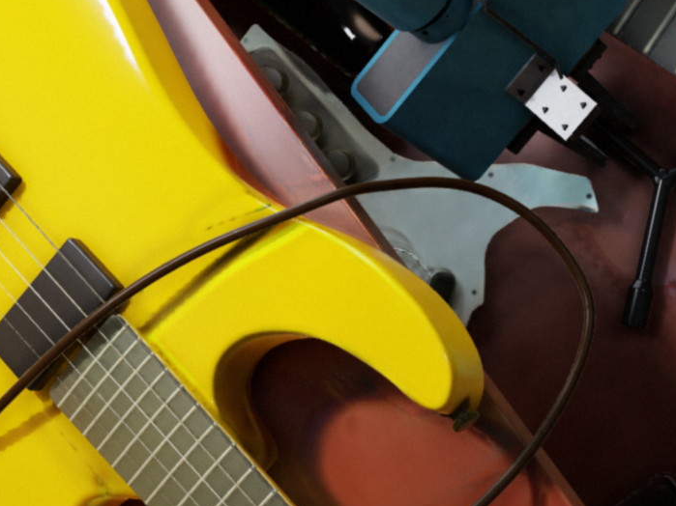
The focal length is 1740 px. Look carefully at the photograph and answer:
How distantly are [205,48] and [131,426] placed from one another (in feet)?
0.664

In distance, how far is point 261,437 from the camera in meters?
0.847

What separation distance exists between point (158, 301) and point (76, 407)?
0.065 meters

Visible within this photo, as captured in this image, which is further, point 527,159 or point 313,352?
point 527,159

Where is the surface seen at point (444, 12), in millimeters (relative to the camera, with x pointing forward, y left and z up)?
(949, -58, 131)

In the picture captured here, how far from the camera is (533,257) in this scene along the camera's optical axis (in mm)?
1103

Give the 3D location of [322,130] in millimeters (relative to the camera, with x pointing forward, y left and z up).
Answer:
(1139, 10, 80)

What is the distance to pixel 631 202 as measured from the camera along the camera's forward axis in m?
1.083

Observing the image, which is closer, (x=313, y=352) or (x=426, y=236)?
(x=313, y=352)

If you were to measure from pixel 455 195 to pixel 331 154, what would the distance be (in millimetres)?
86

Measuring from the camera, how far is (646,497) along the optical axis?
1027 millimetres

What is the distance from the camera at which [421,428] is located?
83.9 centimetres

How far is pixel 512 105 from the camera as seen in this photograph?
1002mm

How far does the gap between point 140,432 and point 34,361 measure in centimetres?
7.0

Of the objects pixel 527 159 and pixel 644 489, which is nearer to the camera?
pixel 644 489

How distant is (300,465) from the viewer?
0.860 metres

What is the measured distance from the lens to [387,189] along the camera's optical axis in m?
0.830

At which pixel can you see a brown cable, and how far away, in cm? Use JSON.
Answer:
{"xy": [565, 253], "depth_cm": 85.0}
